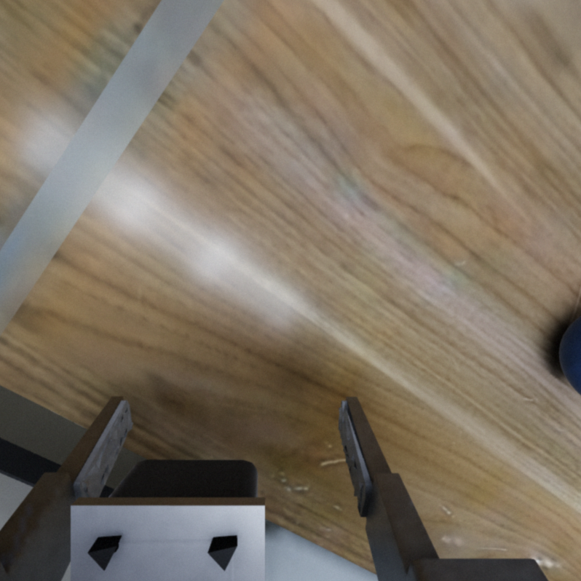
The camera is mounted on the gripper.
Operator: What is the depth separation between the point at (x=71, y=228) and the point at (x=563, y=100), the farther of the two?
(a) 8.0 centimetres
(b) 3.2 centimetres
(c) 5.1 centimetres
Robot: (b)
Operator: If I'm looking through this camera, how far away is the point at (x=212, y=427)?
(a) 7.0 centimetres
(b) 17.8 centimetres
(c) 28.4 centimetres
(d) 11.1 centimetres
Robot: (b)
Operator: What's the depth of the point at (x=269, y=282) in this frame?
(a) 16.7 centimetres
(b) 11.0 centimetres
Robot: (a)
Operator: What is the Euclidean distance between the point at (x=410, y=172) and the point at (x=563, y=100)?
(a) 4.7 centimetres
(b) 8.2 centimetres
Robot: (b)
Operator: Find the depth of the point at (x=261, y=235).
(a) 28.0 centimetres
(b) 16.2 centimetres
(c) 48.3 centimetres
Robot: (b)
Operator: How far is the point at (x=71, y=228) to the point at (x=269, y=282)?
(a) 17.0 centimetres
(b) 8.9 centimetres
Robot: (b)
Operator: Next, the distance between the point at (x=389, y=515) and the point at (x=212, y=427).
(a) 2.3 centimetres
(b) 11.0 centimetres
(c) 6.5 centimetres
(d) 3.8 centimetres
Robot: (b)
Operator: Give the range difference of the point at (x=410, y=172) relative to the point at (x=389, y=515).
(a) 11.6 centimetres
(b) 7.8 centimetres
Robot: (b)
